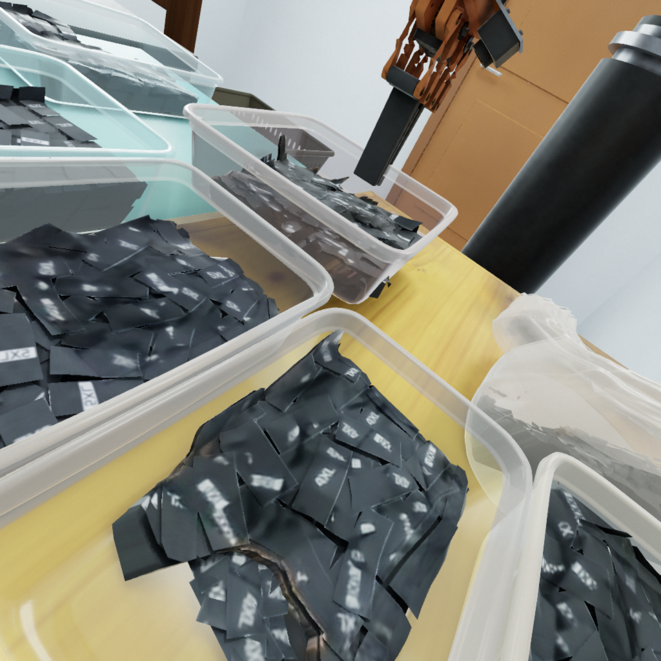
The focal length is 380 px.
Give the depth of the spot at 447,532 relative to the camera. (in mm) Spell it out. One hundred forty-two millimetres.
Tell me the distance between the camera and the spot at 210,479. (in mm) Spell it out. One hundred twenty-eight millimetres.
i need the depth for the spot at 290,556
(in mm) Spell it out. One hundred twenty millimetres.
Give me the depth of the spot at 563,139. (in mm) Spell it out. Five hundred fifty-six millimetres.
Let me know how far beyond the spot at 36,228 the spot at 398,119 sits along the viewing direction. (in mm) Spell it out. One hundred twenty-six millimetres.
Depth to the spot at 328,411, please. (in mm) Spell it out. One hundred sixty-one millimetres.
